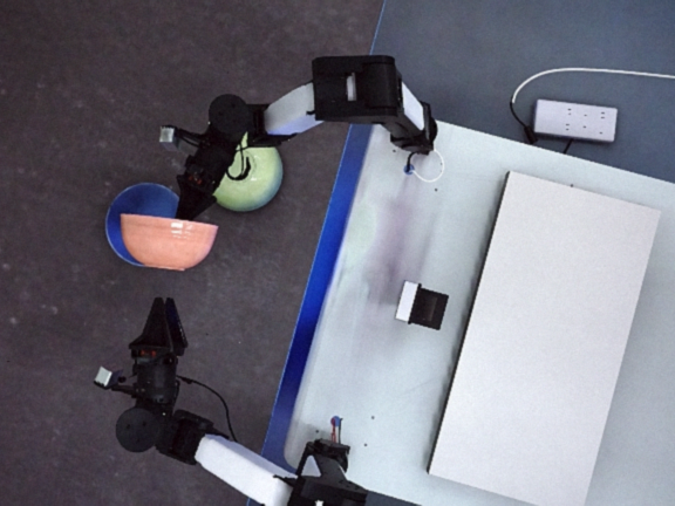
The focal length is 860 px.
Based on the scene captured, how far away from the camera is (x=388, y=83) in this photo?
3.888ft

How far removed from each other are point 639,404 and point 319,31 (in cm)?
88.9

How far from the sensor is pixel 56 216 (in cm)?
156.9

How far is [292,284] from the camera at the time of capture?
156.7 centimetres

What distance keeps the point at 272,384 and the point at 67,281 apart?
16.61 inches

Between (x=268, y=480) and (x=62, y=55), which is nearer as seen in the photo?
(x=268, y=480)

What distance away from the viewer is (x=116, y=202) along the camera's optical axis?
4.943 feet

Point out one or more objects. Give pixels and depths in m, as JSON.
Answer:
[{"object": "orange-pink bowl", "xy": [190, 245], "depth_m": 1.244}, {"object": "power strip", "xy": [568, 117], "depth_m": 2.317}]

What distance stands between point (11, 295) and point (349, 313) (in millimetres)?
624

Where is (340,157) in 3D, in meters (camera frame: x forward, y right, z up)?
(1.579, 0.005, 0.176)

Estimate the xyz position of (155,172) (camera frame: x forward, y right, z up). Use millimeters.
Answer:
(1575, -336, 148)

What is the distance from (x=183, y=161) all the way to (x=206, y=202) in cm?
22.7

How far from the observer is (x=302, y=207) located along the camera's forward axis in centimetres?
157.4

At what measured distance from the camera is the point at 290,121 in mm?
1277

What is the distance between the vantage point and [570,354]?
152.0 cm

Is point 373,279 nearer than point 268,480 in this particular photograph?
No

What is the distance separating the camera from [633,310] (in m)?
1.523
